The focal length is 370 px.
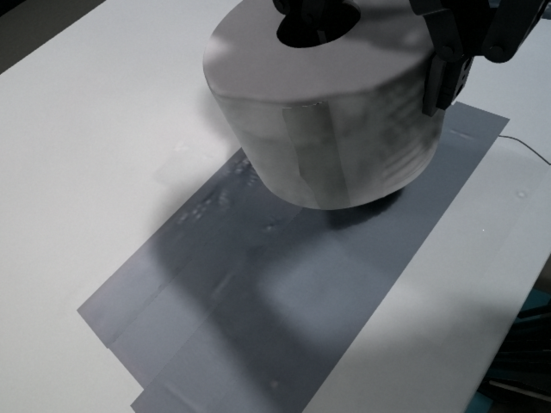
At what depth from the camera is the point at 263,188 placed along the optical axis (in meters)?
0.345

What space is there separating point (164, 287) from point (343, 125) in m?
0.212

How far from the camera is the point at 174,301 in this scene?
30.1cm

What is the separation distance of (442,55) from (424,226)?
16.1 cm

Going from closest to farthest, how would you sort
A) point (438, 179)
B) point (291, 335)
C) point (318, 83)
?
point (318, 83), point (291, 335), point (438, 179)

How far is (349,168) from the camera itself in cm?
20.6

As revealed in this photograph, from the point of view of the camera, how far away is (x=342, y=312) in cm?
26.6

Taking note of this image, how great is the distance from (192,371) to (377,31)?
0.250 metres

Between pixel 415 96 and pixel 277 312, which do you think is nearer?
pixel 415 96

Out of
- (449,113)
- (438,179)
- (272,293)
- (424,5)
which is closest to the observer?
(424,5)

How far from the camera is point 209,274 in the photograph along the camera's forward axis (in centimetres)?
30.7

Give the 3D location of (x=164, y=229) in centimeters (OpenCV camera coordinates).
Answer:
(-10.5, 2.1, 34.5)

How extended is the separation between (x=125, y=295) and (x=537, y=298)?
3.225 feet

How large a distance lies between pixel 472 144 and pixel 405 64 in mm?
192

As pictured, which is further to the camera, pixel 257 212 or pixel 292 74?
pixel 257 212

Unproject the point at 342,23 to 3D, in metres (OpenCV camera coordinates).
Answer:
(0.036, -0.098, 0.197)

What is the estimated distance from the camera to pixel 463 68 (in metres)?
0.163

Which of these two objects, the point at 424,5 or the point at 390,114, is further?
the point at 390,114

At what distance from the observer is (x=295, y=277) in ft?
0.947

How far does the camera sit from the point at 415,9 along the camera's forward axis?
14.2cm

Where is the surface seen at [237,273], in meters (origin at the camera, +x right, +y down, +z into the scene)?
(-0.032, 0.055, 0.302)

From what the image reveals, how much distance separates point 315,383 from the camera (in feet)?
0.801

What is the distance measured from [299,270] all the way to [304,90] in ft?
0.517
